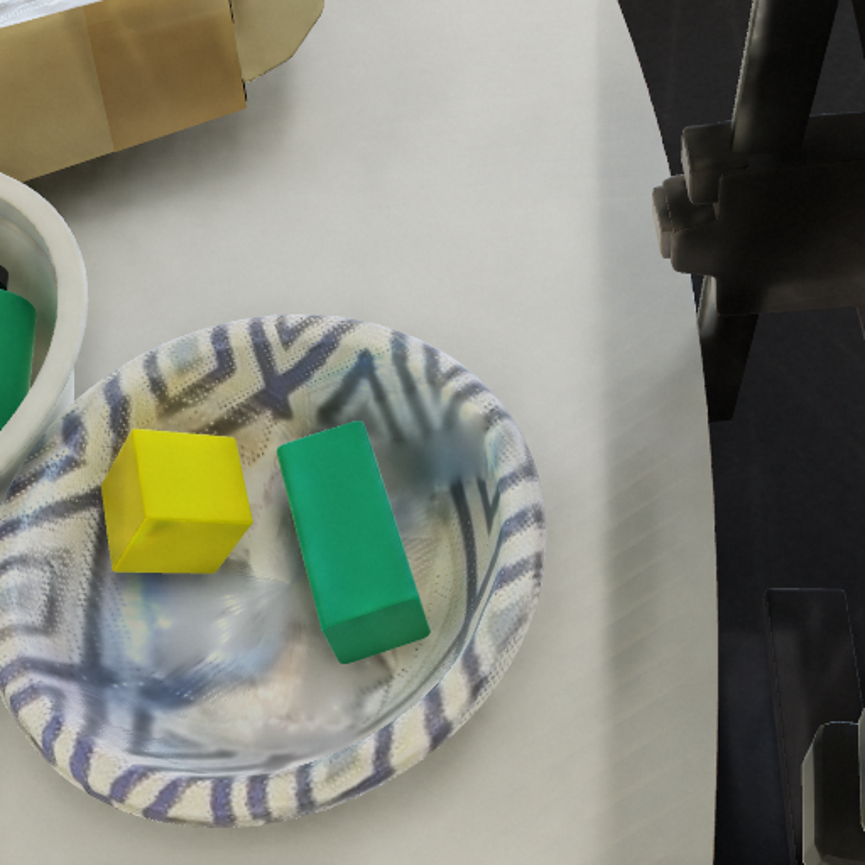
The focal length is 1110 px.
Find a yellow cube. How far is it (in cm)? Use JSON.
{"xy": [171, 497], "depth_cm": 30.2}
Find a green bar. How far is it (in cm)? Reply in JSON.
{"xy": [343, 514], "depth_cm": 30.5}
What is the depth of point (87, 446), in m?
0.323
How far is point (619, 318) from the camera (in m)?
0.367
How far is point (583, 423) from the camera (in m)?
0.346
